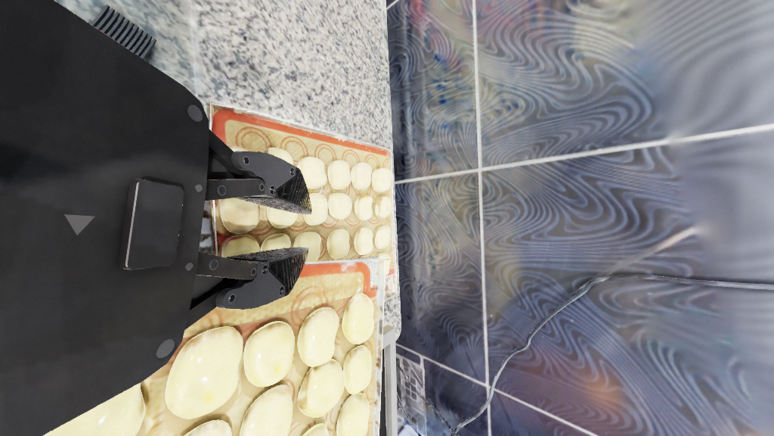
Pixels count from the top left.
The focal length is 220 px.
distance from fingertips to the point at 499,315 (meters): 0.426
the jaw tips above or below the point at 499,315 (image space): above
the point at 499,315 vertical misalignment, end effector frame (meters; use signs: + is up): -0.162
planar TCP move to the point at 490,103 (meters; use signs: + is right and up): 0.250, 0.252
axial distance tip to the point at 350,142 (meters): 0.244
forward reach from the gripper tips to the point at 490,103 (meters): 0.246
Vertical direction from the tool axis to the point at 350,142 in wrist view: up
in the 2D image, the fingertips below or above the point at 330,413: above
